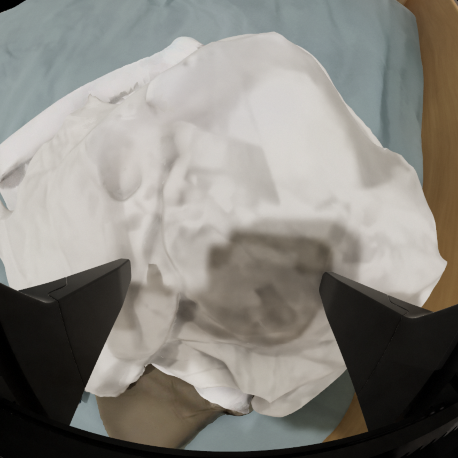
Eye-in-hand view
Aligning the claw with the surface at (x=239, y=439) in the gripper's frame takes 2.4 centimetres right and 22.2 centimetres down.
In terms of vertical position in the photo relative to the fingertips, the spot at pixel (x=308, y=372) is further down.
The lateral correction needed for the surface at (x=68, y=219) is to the left.
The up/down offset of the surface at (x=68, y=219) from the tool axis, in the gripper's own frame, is 1.8 centimetres up.
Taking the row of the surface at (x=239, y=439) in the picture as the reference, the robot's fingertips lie above it.
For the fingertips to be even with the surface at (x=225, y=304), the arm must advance 1.1 centimetres.
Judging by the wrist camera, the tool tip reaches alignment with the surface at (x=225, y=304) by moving down.
